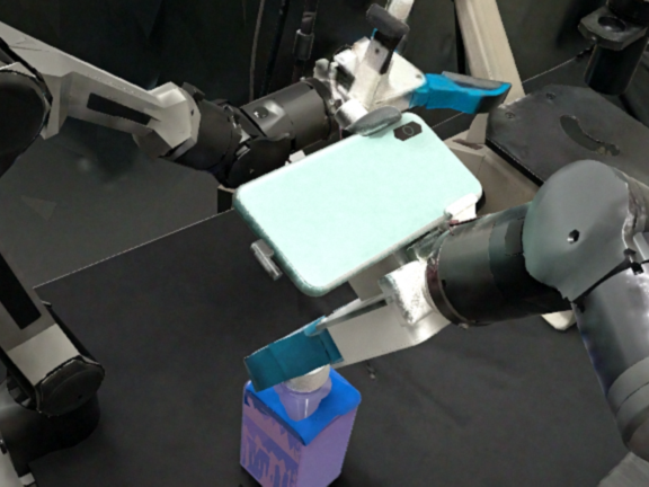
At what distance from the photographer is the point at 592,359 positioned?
30.6 centimetres

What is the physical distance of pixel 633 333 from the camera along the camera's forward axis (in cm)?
28.3

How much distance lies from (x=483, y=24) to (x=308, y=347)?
515 mm

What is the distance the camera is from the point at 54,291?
83.8 cm

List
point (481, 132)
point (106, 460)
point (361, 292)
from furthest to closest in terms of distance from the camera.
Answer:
point (481, 132)
point (106, 460)
point (361, 292)

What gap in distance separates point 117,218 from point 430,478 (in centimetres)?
138.6

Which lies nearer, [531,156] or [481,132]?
[531,156]

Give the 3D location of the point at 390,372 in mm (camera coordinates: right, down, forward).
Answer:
(71, 138, 809)

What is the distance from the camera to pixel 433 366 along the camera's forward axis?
82.1 centimetres

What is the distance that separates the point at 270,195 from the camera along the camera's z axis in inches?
16.14

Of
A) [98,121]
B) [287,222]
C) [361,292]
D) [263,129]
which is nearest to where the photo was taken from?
[287,222]

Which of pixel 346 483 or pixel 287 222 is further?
pixel 346 483

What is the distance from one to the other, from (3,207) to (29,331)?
1.435 meters

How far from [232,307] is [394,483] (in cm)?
26.4

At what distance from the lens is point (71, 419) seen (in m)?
0.688

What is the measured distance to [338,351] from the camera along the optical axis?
0.490m

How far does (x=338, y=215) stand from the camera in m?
0.418

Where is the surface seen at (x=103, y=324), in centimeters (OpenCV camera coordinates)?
(-23.5, 8.6, 81.5)

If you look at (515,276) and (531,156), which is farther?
(531,156)

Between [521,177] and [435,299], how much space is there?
19.81 inches

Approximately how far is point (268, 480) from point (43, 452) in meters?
0.209

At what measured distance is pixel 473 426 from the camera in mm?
775

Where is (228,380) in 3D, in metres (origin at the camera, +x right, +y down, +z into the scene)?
(-0.099, 0.140, 0.783)
